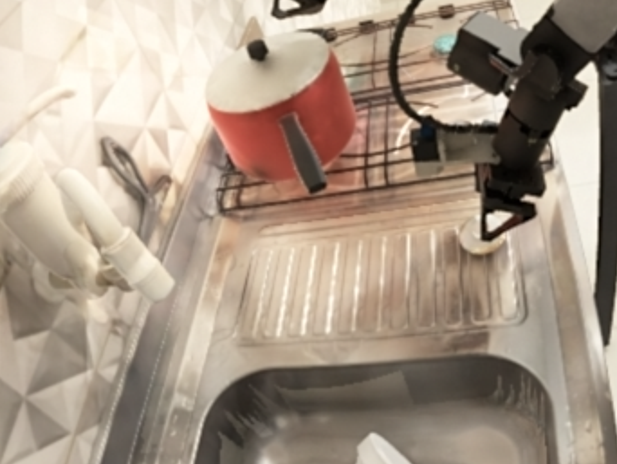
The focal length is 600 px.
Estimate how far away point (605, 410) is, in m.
0.509
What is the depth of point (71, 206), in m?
0.434
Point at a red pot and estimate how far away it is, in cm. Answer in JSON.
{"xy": [325, 134], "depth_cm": 80.6}
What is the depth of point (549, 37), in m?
0.484
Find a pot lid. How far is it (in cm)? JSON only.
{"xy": [275, 64], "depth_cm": 79.8}
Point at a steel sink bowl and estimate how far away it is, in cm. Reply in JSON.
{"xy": [486, 371], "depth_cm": 62.5}
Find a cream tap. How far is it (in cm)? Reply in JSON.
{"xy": [76, 251], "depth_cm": 51.7}
